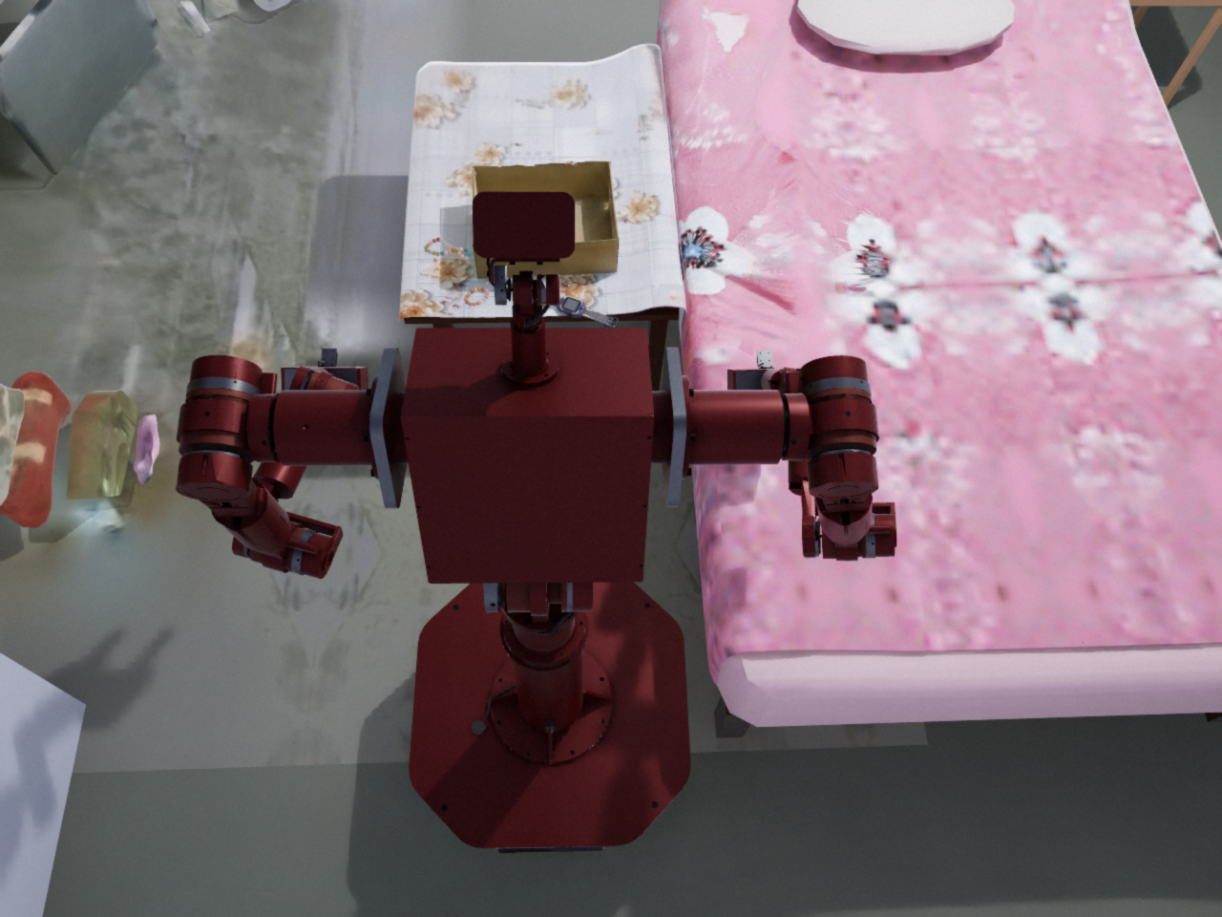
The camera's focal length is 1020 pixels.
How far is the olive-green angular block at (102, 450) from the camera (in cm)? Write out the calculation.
True size: about 27.0 cm
Opposite edges: (99, 497), (107, 390)
Apparent size = sqrt((107 - 99)^2 + (497 - 390)^2) = 107 px
Depth = focal length * true size / apparent size = 1020 * 27.0 / 107 = 257.4 cm
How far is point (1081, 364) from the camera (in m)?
2.22
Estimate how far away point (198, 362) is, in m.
1.25
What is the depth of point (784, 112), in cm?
253.0
